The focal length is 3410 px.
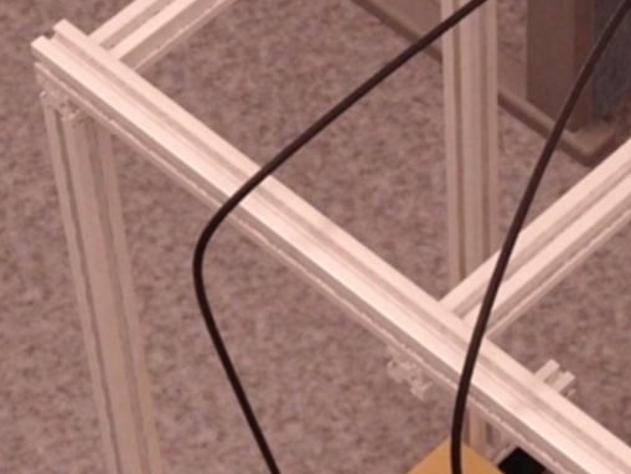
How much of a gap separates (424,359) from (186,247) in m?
0.845

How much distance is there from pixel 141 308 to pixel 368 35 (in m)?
0.266

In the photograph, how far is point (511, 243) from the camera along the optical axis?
4.307 ft

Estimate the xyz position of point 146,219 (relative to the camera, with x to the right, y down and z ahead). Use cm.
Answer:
(-10.9, -1.2, 220.7)

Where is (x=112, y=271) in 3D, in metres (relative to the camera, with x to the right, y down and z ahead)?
(-0.094, 0.016, 1.573)

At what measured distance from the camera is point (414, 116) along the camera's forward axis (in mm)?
2249

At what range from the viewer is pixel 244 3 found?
2.317 metres

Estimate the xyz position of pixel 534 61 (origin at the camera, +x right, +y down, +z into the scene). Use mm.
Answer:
(141, -113, 2189)

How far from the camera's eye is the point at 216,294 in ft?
7.110

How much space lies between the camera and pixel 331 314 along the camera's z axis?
215.3 centimetres

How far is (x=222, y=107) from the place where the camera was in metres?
2.262

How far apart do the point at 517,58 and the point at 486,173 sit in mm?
490

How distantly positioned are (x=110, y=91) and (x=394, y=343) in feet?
0.562

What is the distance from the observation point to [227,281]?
2.173 m

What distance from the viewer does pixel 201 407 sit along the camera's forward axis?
6.937 feet

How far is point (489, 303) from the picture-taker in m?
1.301
